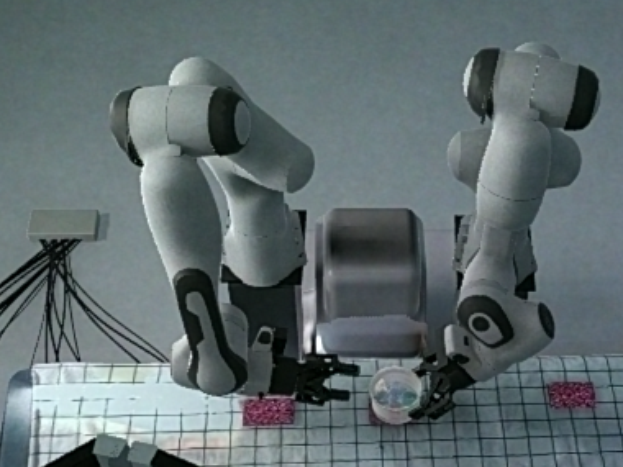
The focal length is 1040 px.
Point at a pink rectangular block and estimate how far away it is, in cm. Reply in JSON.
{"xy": [268, 412], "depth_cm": 201.2}
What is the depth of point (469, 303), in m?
1.804
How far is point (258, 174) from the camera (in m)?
1.885
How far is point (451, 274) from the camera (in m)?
2.700
